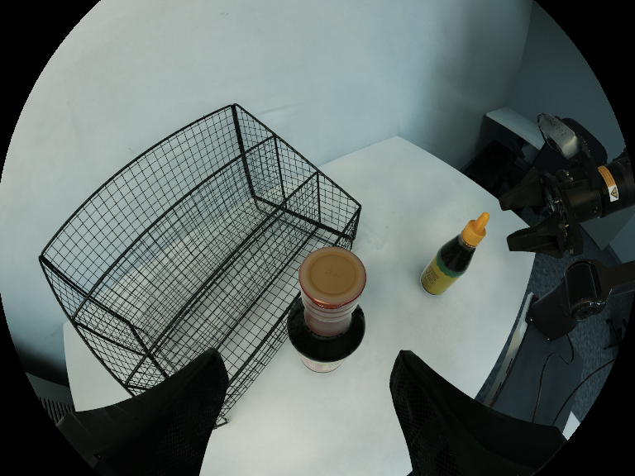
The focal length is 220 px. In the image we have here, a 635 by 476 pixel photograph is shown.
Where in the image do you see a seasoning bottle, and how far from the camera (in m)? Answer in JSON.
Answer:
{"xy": [322, 328], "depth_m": 0.126}

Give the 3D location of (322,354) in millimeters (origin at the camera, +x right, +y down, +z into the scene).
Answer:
(4, 83, 143)

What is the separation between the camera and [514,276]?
1.168ft

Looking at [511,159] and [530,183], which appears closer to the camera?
[530,183]

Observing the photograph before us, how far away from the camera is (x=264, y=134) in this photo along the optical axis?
0.406 metres

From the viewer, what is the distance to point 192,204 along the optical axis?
0.396 meters

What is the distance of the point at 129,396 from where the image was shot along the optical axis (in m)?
0.211

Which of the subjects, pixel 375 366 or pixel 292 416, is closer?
pixel 292 416

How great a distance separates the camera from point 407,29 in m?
0.393

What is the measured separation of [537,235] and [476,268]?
0.246 meters

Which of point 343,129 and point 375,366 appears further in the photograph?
point 343,129

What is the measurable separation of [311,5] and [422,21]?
1.420 feet

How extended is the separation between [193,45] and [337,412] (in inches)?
22.39

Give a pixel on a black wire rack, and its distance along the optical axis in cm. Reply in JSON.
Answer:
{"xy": [239, 135], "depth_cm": 33.4}

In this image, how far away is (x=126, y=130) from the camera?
221mm

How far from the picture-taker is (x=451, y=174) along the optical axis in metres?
0.575

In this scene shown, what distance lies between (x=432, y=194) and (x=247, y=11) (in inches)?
22.31

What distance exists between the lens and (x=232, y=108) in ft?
0.957

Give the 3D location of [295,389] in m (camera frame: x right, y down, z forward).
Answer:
(-0.031, 0.211, 0.258)
